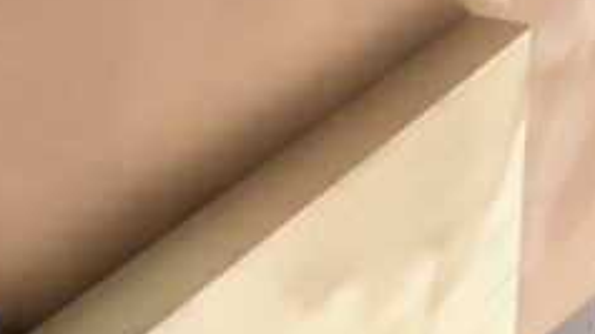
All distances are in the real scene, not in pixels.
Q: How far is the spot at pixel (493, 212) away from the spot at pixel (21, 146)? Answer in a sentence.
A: The distance of the spot at pixel (493, 212) from the spot at pixel (21, 146) is about 143 mm.
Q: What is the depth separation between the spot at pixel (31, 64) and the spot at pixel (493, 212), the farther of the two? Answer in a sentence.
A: How much farther the spot at pixel (493, 212) is than the spot at pixel (31, 64) from the camera: 102 mm.
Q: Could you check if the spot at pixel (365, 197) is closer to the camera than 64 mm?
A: No
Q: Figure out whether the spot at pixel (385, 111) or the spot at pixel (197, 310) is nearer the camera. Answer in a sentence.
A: Of the spot at pixel (197, 310) and the spot at pixel (385, 111), the camera is closer to the spot at pixel (197, 310).
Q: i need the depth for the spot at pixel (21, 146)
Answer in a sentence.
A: As far as I can tell, the spot at pixel (21, 146) is 114 mm from the camera.
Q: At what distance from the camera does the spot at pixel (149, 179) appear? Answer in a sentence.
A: The spot at pixel (149, 179) lies at roughly 135 mm from the camera.
